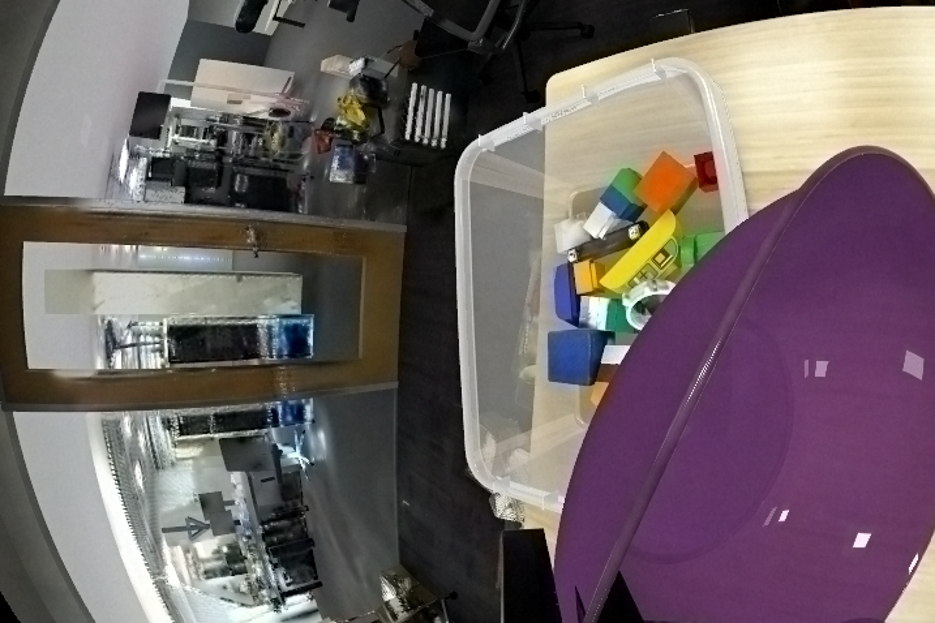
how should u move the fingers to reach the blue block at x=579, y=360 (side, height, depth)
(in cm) right by 6.7 cm, up by 0.0 cm and forward by 31.6 cm
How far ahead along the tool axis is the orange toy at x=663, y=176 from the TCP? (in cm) 25.6 cm
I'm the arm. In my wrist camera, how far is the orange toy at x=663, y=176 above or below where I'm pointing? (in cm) up by 16.4 cm
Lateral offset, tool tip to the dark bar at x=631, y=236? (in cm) right by 11.2 cm
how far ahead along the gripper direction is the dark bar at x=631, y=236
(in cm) 29.0 cm
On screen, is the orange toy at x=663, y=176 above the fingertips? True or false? true
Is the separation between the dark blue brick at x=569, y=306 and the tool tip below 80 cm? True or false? true
